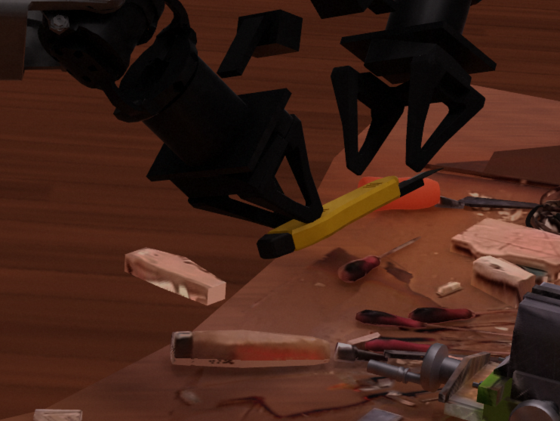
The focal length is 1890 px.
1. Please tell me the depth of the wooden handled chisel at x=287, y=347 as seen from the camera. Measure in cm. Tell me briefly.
I'd say 145 centimeters.
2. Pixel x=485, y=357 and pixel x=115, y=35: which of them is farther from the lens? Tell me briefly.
Pixel x=485, y=357 lies farther out.
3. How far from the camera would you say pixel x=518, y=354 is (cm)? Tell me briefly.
Roughly 131 centimeters.
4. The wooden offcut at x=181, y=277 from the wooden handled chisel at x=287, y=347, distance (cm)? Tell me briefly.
I get 16 centimeters.
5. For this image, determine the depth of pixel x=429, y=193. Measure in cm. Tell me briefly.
The depth is 182 centimeters.
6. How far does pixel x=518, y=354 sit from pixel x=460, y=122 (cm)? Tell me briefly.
I get 19 centimeters.
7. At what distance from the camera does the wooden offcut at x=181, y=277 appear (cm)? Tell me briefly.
Its depth is about 158 centimeters.
